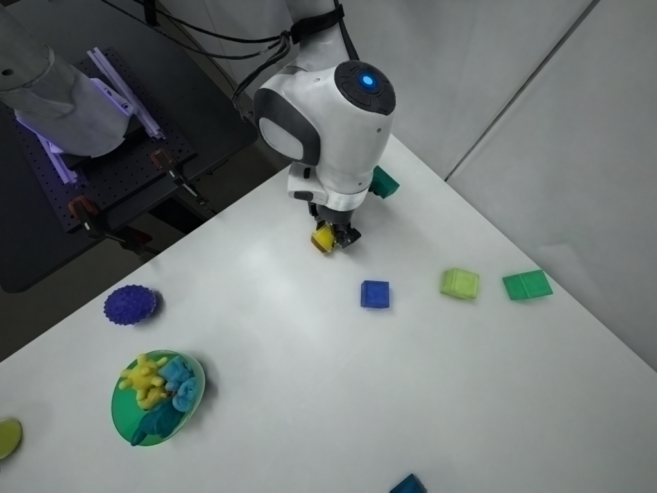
Camera distance of the light green cube @ [465, 281]? 50cm
Is the spot at [523, 324] further back in the scene than the yellow microbe-shaped toy @ [138, 377]? Write 1 for yes and 0 for no. 1
What's the z-distance of the dark teal toy @ [160, 424] from the camera? 39cm
Please tell me the depth of the spot at [110, 193] as seen from the camera. 50cm
Tell me the distance from the viewpoint to the spot at [578, 449]. 46cm
For the log: distance between the purple ball @ [127, 307] and the yellow microbe-shaped toy @ [138, 377]? 14cm
What is the depth value of the purple ball @ [127, 307]? 47cm
